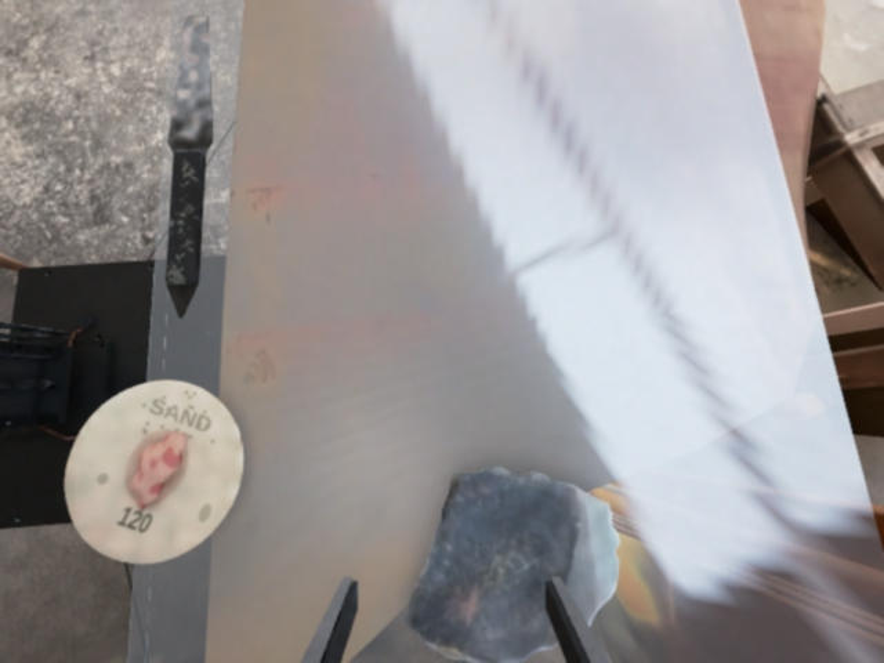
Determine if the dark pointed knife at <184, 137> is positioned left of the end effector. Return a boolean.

true

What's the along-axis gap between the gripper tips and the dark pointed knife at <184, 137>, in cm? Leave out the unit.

5.5

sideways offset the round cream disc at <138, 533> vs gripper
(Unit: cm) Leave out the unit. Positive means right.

-16.3

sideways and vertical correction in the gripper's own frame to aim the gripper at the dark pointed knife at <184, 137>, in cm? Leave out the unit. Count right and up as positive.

(-16.7, 24.0)

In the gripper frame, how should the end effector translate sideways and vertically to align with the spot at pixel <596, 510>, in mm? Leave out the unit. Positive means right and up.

(78, 21)

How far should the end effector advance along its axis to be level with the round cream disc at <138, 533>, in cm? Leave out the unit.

2.7

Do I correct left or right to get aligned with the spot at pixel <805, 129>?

right

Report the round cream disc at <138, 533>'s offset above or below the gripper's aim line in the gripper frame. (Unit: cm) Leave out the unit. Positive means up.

1.1

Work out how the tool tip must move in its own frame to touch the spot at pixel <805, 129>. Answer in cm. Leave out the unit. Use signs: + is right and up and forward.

(24.8, 25.9, 7.5)

